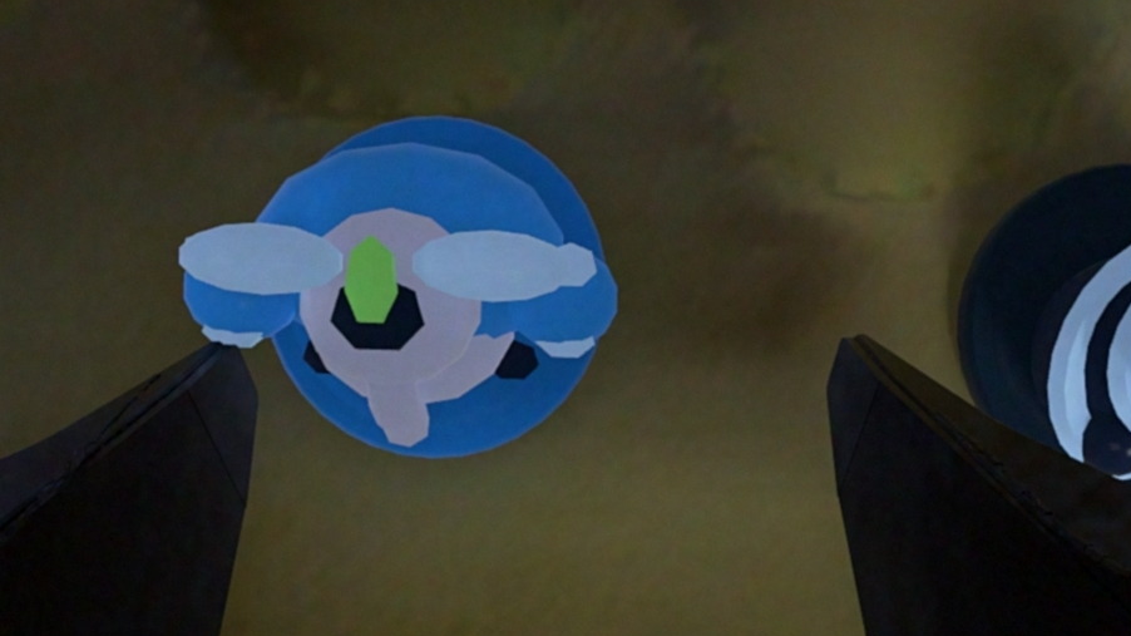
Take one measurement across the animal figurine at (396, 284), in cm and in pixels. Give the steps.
True span ≈ 3.1 cm
Edge pixels: (329, 158), (456, 397)
Apparent span = √((456 - 329)² + (397 - 158)²) = 271 px
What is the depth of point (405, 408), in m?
0.145
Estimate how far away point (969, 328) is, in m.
0.175
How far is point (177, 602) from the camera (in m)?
0.125
